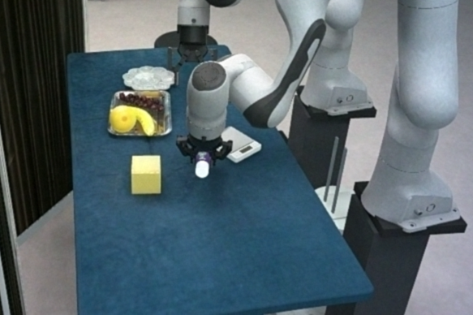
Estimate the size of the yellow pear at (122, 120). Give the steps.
Real size ≈ 7.7 cm
Endpoints: (122, 105), (122, 132)
Size in the image = 132 - 105 = 27 px
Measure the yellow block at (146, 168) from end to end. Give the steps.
Real size ≈ 9.3 cm
Endpoints: (146, 155), (146, 193)
Size in the image = 193 - 155 = 38 px
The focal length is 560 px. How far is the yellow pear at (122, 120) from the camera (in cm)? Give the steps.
Distance = focal length * real size / size in the image = 560 * 7.7 / 27 = 159.7 cm
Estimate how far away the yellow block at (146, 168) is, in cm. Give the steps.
Distance = focal length * real size / size in the image = 560 * 9.3 / 38 = 137.1 cm
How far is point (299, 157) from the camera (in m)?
1.823
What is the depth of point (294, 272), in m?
1.190
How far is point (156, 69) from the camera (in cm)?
197.3
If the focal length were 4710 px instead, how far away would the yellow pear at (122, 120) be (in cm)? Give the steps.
Distance = focal length * real size / size in the image = 4710 * 7.7 / 27 = 1343.2 cm
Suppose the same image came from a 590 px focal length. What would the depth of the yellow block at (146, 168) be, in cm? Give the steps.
Distance = focal length * real size / size in the image = 590 * 9.3 / 38 = 144.4 cm
